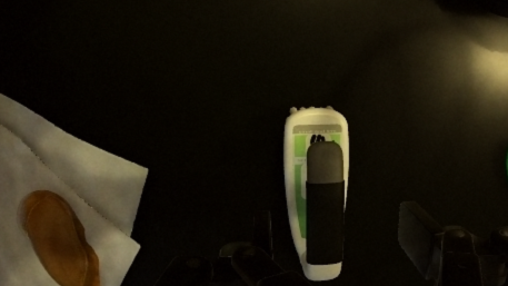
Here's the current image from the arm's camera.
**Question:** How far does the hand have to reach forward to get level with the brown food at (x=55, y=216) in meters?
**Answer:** Approximately 0.062 m

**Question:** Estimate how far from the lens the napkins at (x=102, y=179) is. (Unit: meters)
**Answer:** Approximately 0.223 m

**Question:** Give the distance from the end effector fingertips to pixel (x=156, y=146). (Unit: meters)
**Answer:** Approximately 0.136 m

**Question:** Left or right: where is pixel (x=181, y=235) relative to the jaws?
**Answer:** Left

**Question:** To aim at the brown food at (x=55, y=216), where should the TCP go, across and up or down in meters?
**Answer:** 0.197 m left, 0.034 m down

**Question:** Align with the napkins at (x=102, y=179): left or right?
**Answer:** Left

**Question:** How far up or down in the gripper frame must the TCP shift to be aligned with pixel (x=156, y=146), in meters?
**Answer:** 0.019 m up

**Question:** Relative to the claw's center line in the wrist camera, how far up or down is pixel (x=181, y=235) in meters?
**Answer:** 0.048 m down

